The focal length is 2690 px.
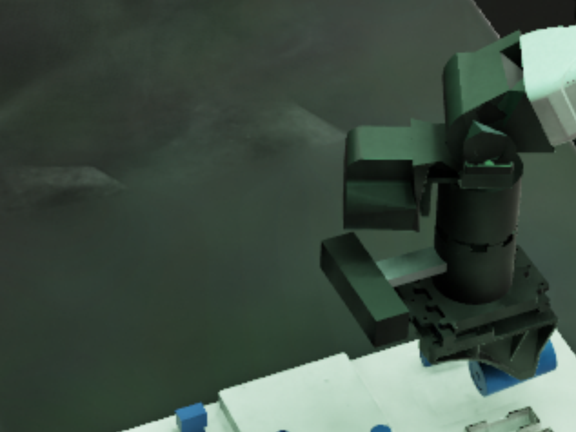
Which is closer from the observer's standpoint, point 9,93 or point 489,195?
point 489,195

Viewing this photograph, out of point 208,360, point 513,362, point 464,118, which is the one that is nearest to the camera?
point 464,118

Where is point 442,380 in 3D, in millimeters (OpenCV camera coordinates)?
(118, 126, 2063)

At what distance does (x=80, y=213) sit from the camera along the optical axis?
222.2cm

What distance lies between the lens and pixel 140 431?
2027mm

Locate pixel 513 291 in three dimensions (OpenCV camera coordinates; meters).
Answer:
(0.158, 0.053, 1.893)

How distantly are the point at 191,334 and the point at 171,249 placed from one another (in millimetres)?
101

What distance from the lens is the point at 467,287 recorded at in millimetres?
1872

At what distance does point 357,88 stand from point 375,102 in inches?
1.00

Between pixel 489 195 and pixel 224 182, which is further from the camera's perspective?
pixel 224 182

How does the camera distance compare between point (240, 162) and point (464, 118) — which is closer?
point (464, 118)

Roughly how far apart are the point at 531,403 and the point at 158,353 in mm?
293

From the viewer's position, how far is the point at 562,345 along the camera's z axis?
2089 millimetres

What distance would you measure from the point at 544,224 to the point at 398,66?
0.237 m

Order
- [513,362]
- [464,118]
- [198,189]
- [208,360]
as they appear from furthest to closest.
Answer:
[198,189]
[208,360]
[513,362]
[464,118]

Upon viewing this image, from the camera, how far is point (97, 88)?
7.693 ft

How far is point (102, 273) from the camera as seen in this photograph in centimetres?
216.8

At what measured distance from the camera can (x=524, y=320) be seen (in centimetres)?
190.5

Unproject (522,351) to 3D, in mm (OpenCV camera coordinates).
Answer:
(169, 98, 1944)

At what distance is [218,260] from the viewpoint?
2.177 m

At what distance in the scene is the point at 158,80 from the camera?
7.713 feet

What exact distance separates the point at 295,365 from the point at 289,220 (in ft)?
0.554

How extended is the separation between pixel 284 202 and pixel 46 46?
0.301 m
